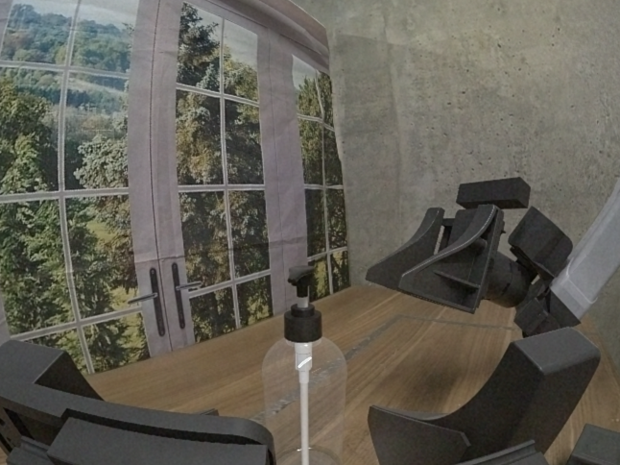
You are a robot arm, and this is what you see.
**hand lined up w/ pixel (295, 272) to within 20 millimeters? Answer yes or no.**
No.

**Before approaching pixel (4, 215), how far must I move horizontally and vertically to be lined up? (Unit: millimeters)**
Left 396 millimeters; up 54 millimeters.

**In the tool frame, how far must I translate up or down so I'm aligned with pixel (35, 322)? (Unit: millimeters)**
Down 105 millimeters.

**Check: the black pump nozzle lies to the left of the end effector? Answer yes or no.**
No.

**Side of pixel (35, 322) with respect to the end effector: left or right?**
Left.

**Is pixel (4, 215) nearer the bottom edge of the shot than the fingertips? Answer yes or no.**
No.

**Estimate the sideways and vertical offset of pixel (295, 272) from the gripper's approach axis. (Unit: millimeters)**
Right 2 millimeters; up 35 millimeters.

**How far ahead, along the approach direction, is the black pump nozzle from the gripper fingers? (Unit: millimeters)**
96 millimeters.

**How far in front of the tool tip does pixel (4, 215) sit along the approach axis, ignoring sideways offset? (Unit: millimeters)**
206 millimeters.

